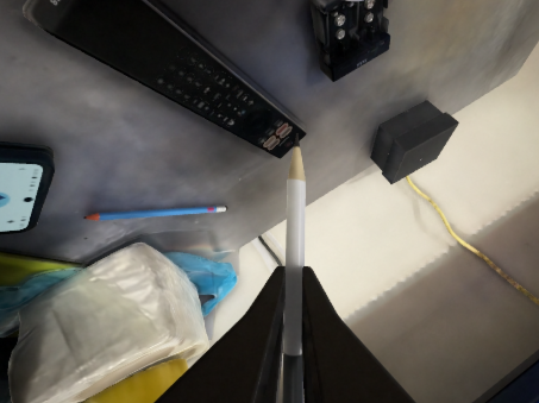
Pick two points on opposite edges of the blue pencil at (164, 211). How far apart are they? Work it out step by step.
True span ~ 15.3 cm
Edge pixels: (83, 218), (227, 207)
Span in the image = sqrt((227 - 83)**2 + (218 - 207)**2) = 144 px
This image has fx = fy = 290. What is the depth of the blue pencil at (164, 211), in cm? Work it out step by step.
Depth = focal length * true span / span in the image = 290 * 15.3 / 144 = 30.8 cm
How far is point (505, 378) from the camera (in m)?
0.306
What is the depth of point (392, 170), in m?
0.460
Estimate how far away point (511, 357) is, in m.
0.395
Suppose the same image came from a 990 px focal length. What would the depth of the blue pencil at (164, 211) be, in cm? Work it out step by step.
Depth = focal length * true span / span in the image = 990 * 15.3 / 144 = 105.2 cm
